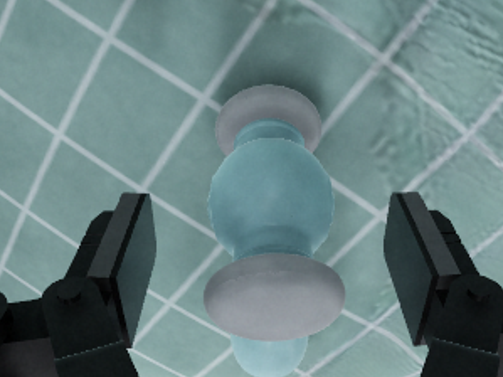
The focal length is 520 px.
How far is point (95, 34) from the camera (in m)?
0.170
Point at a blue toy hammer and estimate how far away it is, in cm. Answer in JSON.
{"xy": [254, 202], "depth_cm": 12.6}
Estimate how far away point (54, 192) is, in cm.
20.4
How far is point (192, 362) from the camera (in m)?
0.241
